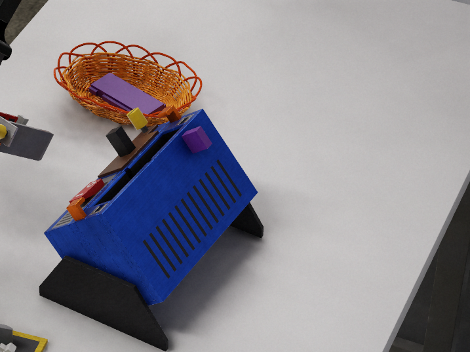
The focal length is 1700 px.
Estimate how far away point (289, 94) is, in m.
2.01
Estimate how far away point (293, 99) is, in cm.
200.4
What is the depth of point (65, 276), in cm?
171.3
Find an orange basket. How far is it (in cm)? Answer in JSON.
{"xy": [107, 110], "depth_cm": 194.1}
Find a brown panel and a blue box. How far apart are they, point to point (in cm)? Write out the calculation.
Brown panel: pixel (118, 141), depth ≈ 175.6 cm
Blue box: pixel (105, 278), depth ≈ 168.0 cm
Difference in the image plane ≈ 13.9 cm
Depth difference = 175.6 - 168.0 = 7.6 cm
Straight-line distance = √(difference in the image plane² + depth difference²) = √(13.9² + 7.6²) = 15.8 cm
